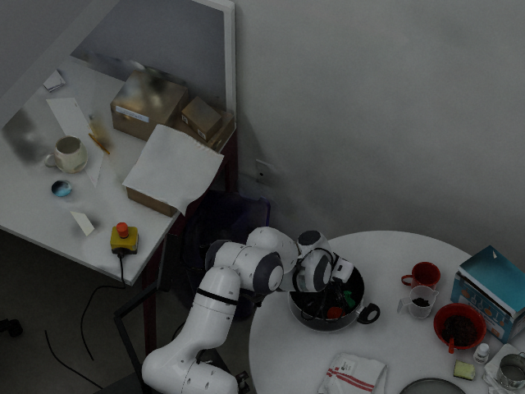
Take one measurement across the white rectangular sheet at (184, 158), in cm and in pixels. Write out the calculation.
Physical span ≈ 26.0 cm
Edges: (149, 138), (214, 176)
Span in the image = √((214 − 149)² + (176 − 138)²) = 75 px
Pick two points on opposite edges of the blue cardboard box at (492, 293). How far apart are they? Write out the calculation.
Physical span ≈ 18.6 cm
Edges: (478, 312), (516, 266)
Span in the image = √((516 − 478)² + (312 − 266)²) = 60 px
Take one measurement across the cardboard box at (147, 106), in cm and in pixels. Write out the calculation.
Physical span ≈ 23.3 cm
Edges: (116, 94), (177, 118)
Span in the image = √((177 − 116)² + (118 − 94)²) = 66 px
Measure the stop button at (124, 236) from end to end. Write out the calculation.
Physical span ≈ 11.7 cm
Edges: (122, 258), (126, 224)
Span in the image = √((126 − 122)² + (258 − 224)²) = 34 px
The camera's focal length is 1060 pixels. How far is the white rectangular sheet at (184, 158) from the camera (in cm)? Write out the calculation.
Depth = focal length × physical span ÷ span in the image = 1060 × 26.0 ÷ 75 = 367.5 cm
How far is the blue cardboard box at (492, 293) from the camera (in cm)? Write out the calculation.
Depth = focal length × physical span ÷ span in the image = 1060 × 18.6 ÷ 60 = 328.6 cm
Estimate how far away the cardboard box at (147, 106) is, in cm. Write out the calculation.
Depth = focal length × physical span ÷ span in the image = 1060 × 23.3 ÷ 66 = 374.2 cm
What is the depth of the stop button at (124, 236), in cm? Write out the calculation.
Depth = focal length × physical span ÷ span in the image = 1060 × 11.7 ÷ 34 = 364.8 cm
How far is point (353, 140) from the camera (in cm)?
373.1
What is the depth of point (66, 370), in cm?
412.1
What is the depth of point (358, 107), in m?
3.59
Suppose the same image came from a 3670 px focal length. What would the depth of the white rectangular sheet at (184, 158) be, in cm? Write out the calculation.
Depth = focal length × physical span ÷ span in the image = 3670 × 26.0 ÷ 75 = 1272.3 cm
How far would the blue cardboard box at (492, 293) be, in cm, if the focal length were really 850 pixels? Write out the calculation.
Depth = focal length × physical span ÷ span in the image = 850 × 18.6 ÷ 60 = 263.5 cm
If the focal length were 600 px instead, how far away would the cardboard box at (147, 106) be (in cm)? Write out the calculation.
Depth = focal length × physical span ÷ span in the image = 600 × 23.3 ÷ 66 = 211.8 cm
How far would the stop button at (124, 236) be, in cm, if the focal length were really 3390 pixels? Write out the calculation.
Depth = focal length × physical span ÷ span in the image = 3390 × 11.7 ÷ 34 = 1166.6 cm
